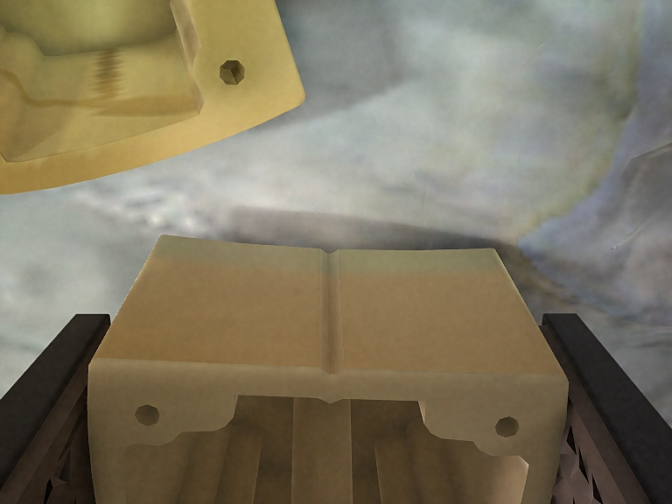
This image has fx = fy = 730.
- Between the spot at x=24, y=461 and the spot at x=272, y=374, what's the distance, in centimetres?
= 2.3
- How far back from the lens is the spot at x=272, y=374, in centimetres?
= 6.9
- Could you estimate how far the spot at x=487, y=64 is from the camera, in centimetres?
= 9.7
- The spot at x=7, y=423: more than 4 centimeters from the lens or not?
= yes
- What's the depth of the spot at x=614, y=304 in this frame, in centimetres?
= 10.8
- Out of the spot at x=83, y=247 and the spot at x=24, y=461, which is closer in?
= spot at x=24, y=461
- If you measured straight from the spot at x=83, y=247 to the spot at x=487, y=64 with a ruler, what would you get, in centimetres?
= 7.0
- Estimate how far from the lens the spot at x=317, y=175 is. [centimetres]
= 10.9
